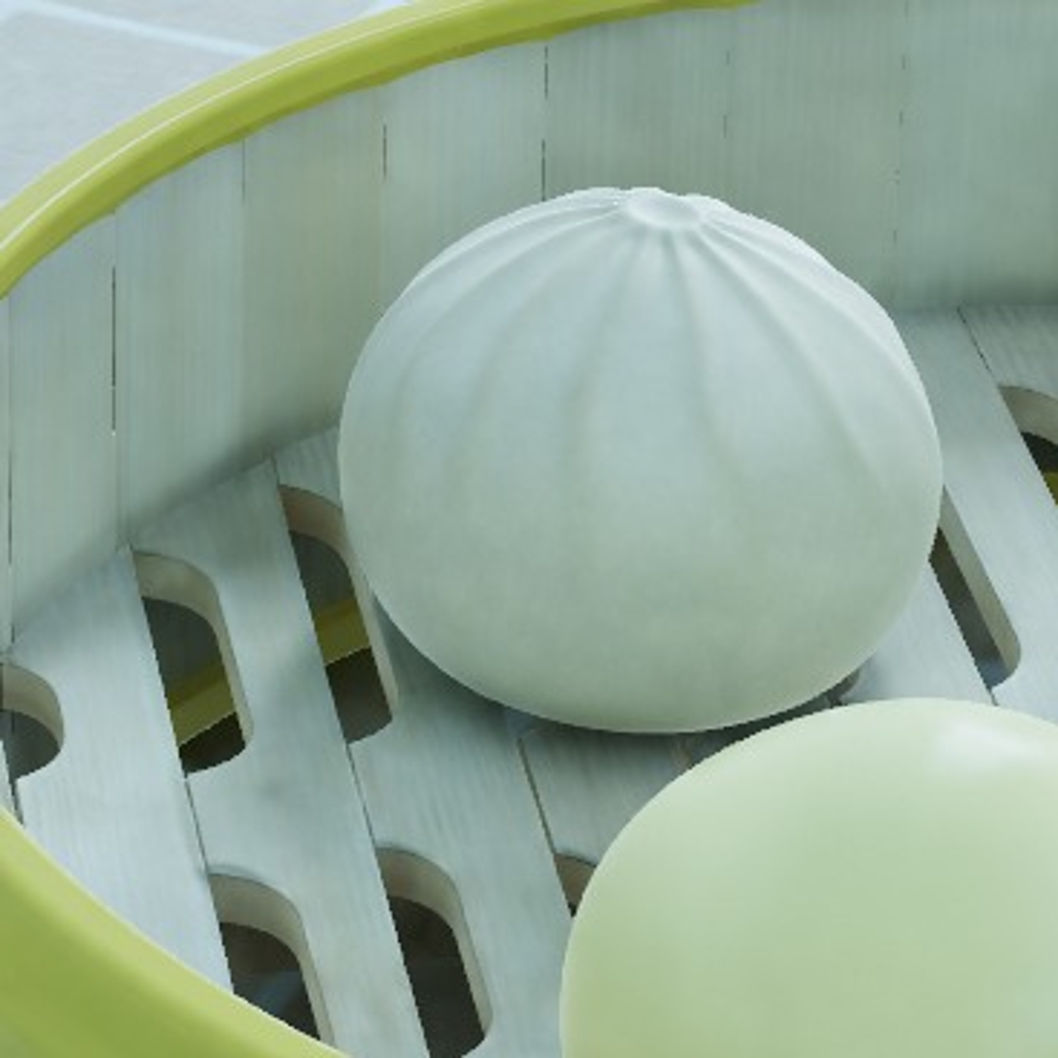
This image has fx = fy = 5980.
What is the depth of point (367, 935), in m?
0.476
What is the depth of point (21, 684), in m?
0.510
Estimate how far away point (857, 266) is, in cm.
57.1
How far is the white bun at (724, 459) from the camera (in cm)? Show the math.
Physical span ≈ 5.1 cm
Edges: (338, 459), (942, 459)
Span in the image = 942 − 338 = 604 px
Distance from the camera = focal length × physical span ÷ span in the image = 5980 × 5.1 ÷ 604 = 50.5 cm
